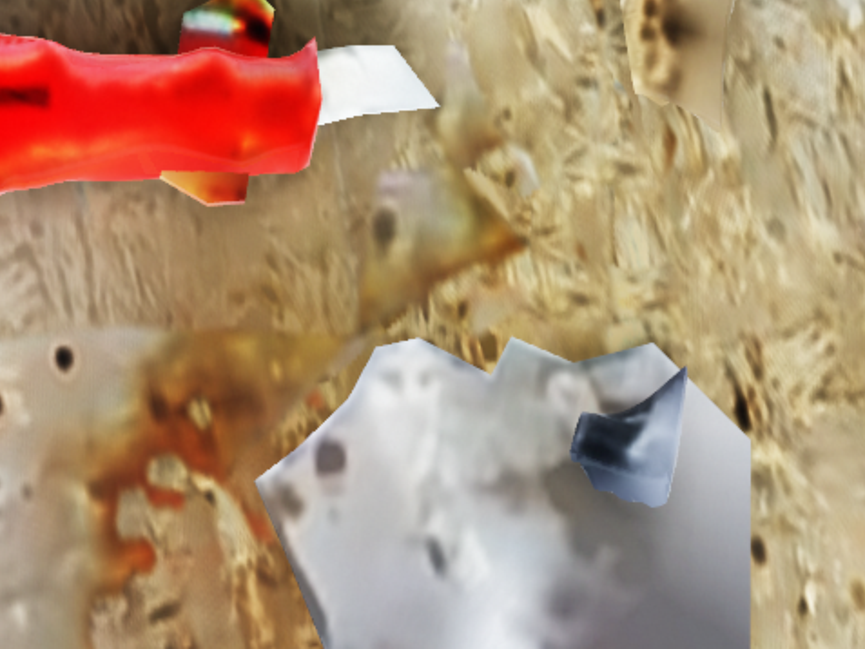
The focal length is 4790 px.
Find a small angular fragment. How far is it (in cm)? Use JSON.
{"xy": [635, 446], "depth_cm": 144.0}
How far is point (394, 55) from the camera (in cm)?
146.8
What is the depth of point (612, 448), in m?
1.438
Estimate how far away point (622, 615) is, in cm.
144.2
